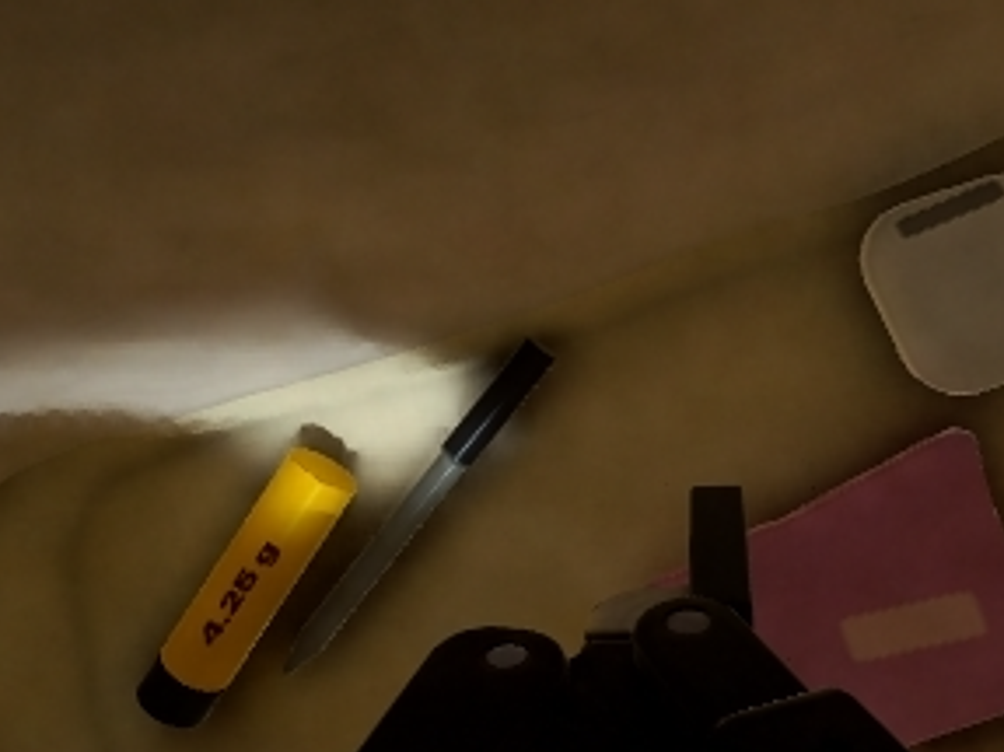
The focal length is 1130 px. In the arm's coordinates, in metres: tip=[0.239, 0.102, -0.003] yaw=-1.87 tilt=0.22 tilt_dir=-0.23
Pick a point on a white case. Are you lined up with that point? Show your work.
White case: at (960, 274)
Spot straight below the gripper: (871, 452)
Gap right in the image ≈ 0.014 m
Gap up in the image ≈ 0.038 m
Image right, in the arm's axes = (cos(yaw), sin(yaw)) = (cos(-1.87), sin(-1.87)) = (-0.295, -0.956)
Image up, in the arm's axes = (-sin(yaw), cos(yaw)) = (0.956, -0.295)
Move = gap right × image right + gap up × image up = 0.014 × (-0.295, -0.956) + 0.038 × (0.956, -0.295) = (0.032, -0.025) m
New position = tip + move = (0.239, 0.102) + (0.032, -0.025) = (0.271, 0.077) m
Length of the move = √(0.032² + (-0.025)²) = 0.041 m
Lined up (within 0.02 m)? 0.041 ≥ 0.02, so no
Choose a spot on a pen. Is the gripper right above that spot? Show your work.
Pen: at (320, 634)
Spot straight below the gripper: (871, 452)
Gap right in the image ≈ -0.119 m
Gap up in the image ≈ -0.037 m
Image right, in the arm's axes = (cos(yaw), sin(yaw)) = (cos(-1.87), sin(-1.87)) = (-0.295, -0.956)
Image up, in the arm's axes = (-sin(yaw), cos(yaw)) = (0.956, -0.295)
Move = gap right × image right + gap up × image up = -0.119 × (-0.295, -0.956) + (-0.037) × (0.956, -0.295) = (0.000, 0.125) m
New position = tip + move = (0.239, 0.102) + (0.000, 0.125) = (0.239, 0.227) m
Length of the move = √(0.000² + 0.125²) = 0.125 m
Lined up (within 0.02 m)? 0.125 ≥ 0.02, so no
